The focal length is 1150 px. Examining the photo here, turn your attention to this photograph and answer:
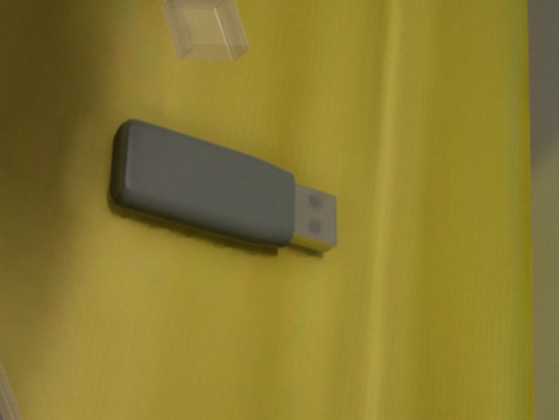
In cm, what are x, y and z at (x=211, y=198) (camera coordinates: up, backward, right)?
(0.2, -22.4, -1.3)

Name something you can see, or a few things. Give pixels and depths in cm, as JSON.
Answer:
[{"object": "grey usb drive", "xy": [140, 168], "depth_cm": 21.7}]

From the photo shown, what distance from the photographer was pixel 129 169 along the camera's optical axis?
0.22 m

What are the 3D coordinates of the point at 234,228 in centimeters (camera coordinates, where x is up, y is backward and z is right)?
(-0.4, -22.6, -0.9)

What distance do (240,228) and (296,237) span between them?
0.01 metres

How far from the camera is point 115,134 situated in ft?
0.73

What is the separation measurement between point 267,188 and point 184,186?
0.02 m

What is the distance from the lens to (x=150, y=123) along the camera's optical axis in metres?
0.22

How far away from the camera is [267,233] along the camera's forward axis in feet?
0.75

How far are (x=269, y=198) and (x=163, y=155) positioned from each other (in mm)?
25

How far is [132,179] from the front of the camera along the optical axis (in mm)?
215

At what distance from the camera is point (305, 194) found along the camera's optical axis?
0.24 meters

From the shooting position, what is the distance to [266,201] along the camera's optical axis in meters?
0.23

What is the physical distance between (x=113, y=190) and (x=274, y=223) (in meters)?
0.03

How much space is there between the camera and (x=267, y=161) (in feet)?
0.78
